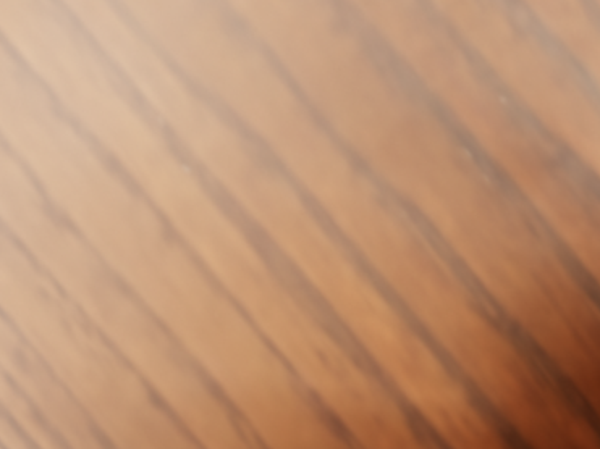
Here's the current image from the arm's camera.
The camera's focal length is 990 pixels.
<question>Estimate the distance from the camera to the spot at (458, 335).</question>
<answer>about 5.3 inches</answer>
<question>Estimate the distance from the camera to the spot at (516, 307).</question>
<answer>about 5.3 inches</answer>
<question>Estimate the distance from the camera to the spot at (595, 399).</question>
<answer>about 5.3 inches</answer>
